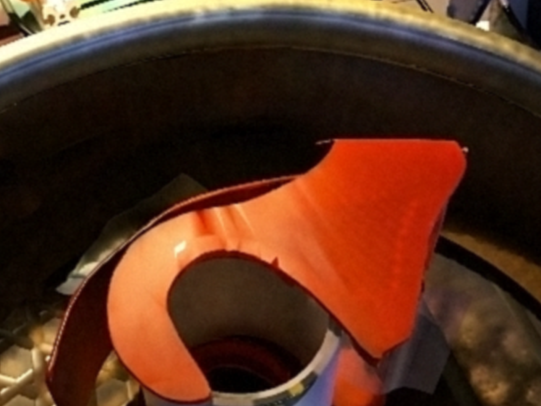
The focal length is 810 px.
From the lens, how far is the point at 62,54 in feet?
0.67

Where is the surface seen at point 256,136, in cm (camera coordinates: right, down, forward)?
(-0.4, -2.1, 25.7)

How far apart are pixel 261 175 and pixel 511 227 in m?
0.08

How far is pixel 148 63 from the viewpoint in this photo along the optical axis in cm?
22.2

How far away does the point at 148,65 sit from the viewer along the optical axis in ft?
0.73

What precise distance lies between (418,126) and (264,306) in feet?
0.27

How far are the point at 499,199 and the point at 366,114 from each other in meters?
0.05

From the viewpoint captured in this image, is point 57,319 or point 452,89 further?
point 452,89

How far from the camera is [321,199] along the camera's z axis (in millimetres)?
177

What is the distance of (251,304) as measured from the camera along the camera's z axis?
203 mm

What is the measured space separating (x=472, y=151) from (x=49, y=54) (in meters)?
0.13

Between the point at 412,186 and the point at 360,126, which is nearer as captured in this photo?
the point at 412,186

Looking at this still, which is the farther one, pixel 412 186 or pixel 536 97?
pixel 536 97

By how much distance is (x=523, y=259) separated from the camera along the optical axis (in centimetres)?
25.0

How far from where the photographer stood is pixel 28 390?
206 millimetres

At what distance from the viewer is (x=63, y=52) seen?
203mm

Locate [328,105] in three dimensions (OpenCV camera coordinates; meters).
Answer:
(0.018, -0.030, 0.251)
